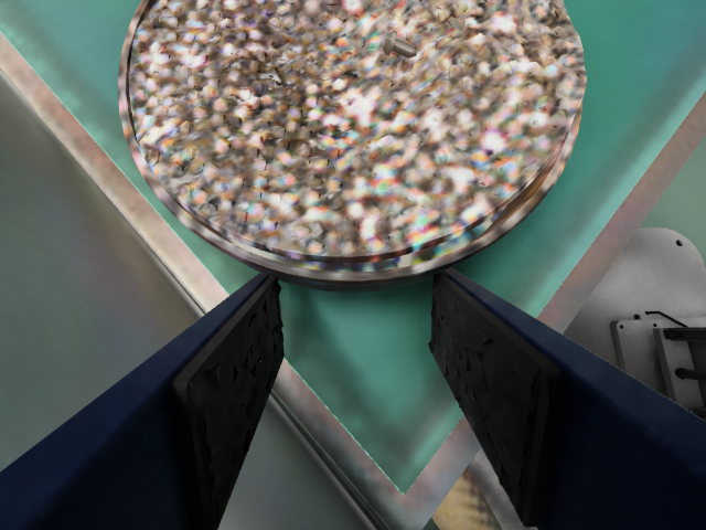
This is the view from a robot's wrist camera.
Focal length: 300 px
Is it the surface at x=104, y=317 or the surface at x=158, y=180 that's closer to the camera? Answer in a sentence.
The surface at x=158, y=180 is closer.
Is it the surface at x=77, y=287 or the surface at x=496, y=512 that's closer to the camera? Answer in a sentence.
The surface at x=77, y=287 is closer.
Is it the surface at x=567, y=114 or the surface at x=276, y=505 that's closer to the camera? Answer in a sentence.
The surface at x=567, y=114 is closer.
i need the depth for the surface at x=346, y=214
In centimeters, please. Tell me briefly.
Around 7.5 cm.
